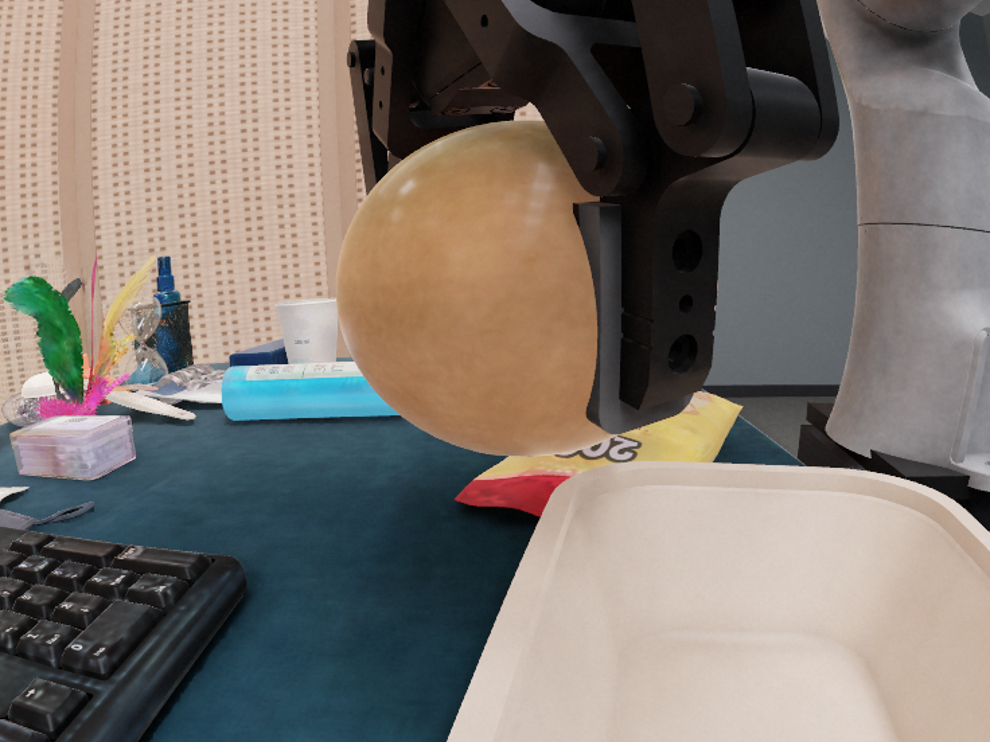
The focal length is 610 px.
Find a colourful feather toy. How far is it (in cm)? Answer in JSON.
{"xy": [54, 320], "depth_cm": 43.4}
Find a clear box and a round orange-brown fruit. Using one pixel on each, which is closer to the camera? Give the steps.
Clear box: at (47, 446), depth ≈ 35.0 cm
Round orange-brown fruit: at (425, 308), depth ≈ 9.2 cm
Compare the depths: 9.2 < 35.0
Closer to the camera: round orange-brown fruit
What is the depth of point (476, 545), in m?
0.255
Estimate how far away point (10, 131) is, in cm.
80.9
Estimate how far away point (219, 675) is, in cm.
16.9
